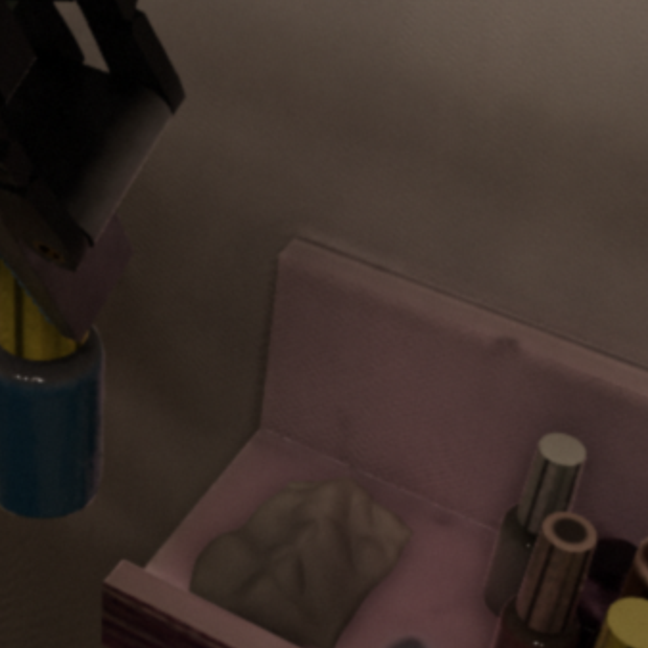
Between the surface at (464, 349) and the blue polish bottle at (50, 468), the one lying at greater depth is the surface at (464, 349).
Between the surface at (31, 434) and the surface at (591, 532), the one lying at greater depth is the surface at (591, 532).
Between the surface at (395, 558) and the surface at (52, 278), the one lying at greater depth is the surface at (395, 558).
From the lens, the surface at (614, 558) is about 49 cm away.
The surface at (501, 553) lies at roughly 52 cm from the camera.
The surface at (614, 558) and the blue polish bottle at (50, 468) are 24 cm apart.
